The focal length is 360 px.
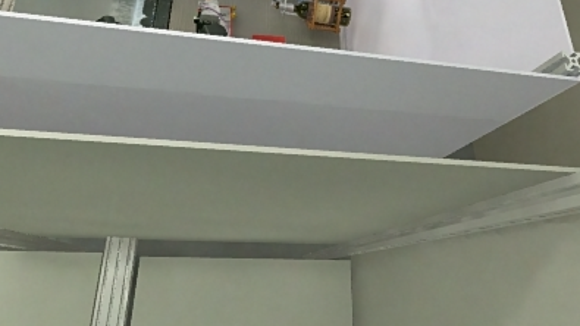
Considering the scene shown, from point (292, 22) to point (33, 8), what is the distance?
0.99 m

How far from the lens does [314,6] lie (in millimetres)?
1323

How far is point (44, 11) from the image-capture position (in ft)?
4.49

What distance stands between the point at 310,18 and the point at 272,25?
21.0cm

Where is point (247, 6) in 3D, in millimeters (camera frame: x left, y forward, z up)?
(180, 1526, 677)

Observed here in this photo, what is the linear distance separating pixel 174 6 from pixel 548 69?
137.9 cm

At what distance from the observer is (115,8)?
1419 millimetres

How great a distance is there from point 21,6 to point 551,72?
5.522 feet

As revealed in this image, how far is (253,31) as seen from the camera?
1495 mm

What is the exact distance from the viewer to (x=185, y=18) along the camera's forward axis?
1.46 meters

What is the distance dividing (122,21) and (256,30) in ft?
1.70

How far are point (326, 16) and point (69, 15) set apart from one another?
97.9 cm

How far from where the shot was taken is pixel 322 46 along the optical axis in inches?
60.19

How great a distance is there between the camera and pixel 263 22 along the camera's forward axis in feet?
4.97

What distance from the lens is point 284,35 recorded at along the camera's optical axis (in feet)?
4.96

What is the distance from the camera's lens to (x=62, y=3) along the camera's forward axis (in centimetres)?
138.8

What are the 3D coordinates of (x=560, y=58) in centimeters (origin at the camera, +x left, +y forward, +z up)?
(-35.8, 47.1, 14.3)

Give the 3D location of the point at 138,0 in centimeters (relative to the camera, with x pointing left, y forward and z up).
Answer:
(60.5, 144.5, 66.2)
